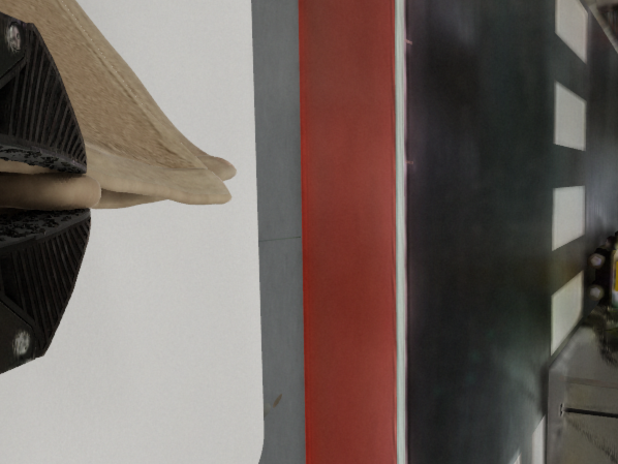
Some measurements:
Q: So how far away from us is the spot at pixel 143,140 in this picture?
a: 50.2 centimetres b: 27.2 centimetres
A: b
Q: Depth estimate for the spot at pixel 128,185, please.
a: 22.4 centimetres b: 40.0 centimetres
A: a
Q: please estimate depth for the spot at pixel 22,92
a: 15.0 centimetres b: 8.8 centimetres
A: a
